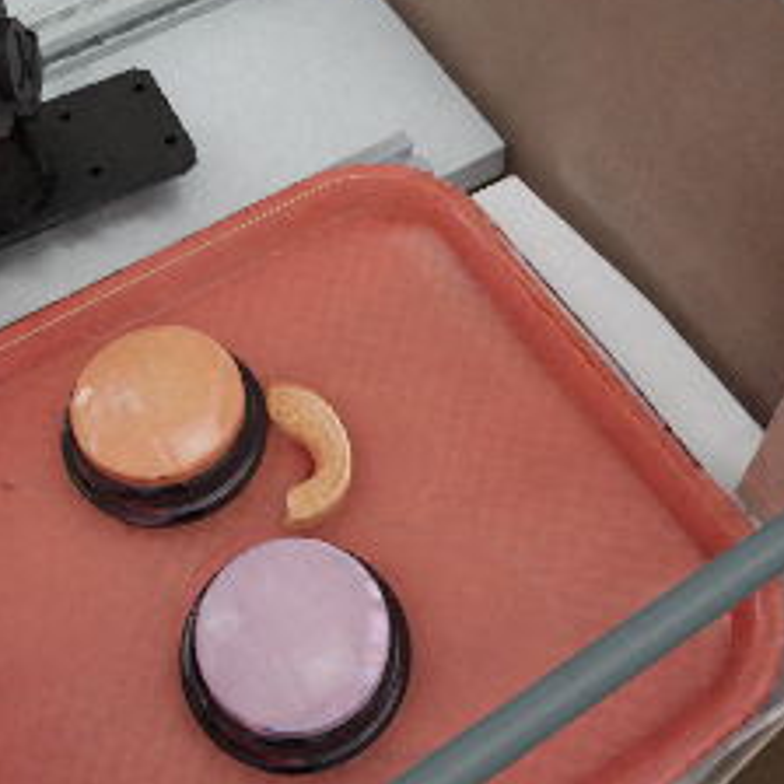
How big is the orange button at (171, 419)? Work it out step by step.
Physical size ≈ 8.3 cm
Edge pixels: (88, 503), (234, 357)
Size in pixels = √((234 − 88)² + (503 − 357)²) = 206 px
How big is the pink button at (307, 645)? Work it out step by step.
Physical size ≈ 8.5 cm
Edge pixels: (212, 741), (379, 574)
Size in pixels = √((379 − 212)² + (741 − 574)²) = 236 px
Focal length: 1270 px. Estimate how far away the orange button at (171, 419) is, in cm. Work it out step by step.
Distance = focal length × physical size ÷ size in pixels = 1270 × 8.3 ÷ 206 = 51.2 cm
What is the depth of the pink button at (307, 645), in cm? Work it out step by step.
Distance = focal length × physical size ÷ size in pixels = 1270 × 8.5 ÷ 236 = 45.7 cm
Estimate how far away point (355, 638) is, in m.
0.454
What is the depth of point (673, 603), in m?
0.232
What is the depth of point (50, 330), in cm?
56.4
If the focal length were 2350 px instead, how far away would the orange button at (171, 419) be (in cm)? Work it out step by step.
Distance = focal length × physical size ÷ size in pixels = 2350 × 8.3 ÷ 206 = 94.7 cm
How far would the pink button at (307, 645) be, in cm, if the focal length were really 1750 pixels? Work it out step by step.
Distance = focal length × physical size ÷ size in pixels = 1750 × 8.5 ÷ 236 = 63.0 cm
